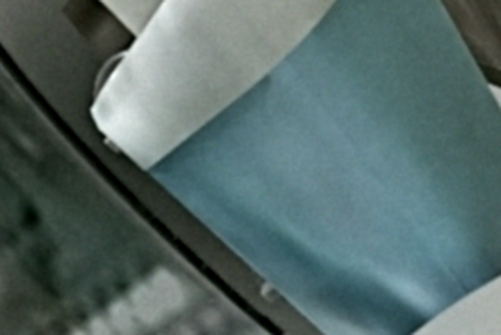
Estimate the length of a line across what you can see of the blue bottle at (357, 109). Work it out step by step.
Real size: about 6.6 cm
Endpoints: (194, 214), (463, 42)
Apparent size = sqrt((463 - 194)^2 + (214 - 42)^2) = 319 px
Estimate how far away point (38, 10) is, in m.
0.15
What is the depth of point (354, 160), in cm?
6.4
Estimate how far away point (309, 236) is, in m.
0.08
